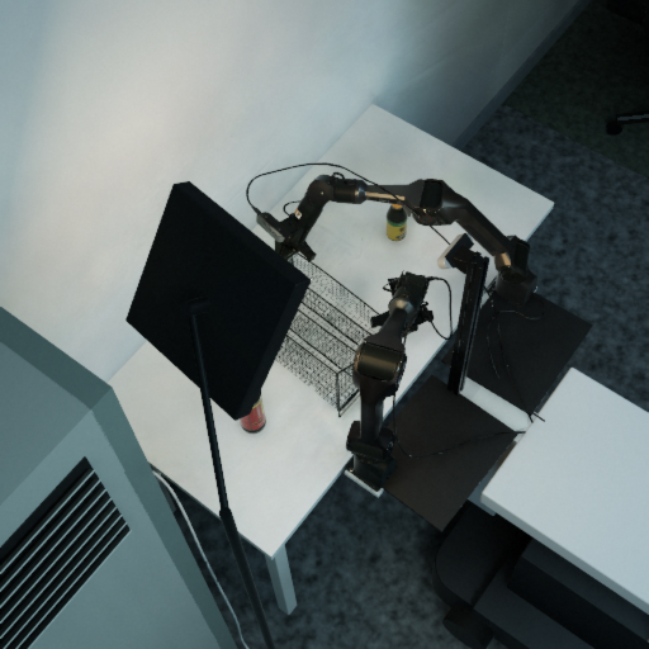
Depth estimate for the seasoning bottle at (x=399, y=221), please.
2.57 meters

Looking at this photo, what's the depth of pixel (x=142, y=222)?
2.22 meters

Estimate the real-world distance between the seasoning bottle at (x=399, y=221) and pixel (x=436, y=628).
1.18 meters

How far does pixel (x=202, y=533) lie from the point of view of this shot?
3.05 meters

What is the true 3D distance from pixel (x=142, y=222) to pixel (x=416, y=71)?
1.19 meters

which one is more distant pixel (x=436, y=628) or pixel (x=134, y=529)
pixel (x=436, y=628)

